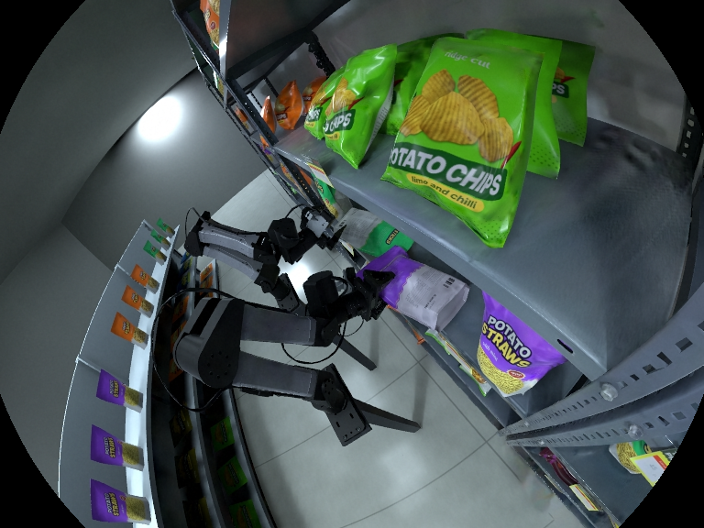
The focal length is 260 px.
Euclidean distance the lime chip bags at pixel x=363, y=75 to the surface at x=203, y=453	1.772 m
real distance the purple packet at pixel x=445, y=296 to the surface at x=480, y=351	0.154 m
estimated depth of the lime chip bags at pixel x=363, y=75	0.352 m
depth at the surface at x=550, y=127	0.206 m
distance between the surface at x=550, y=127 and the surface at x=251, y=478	1.983 m
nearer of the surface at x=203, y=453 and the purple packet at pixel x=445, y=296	the purple packet at pixel x=445, y=296
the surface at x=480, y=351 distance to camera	0.408 m
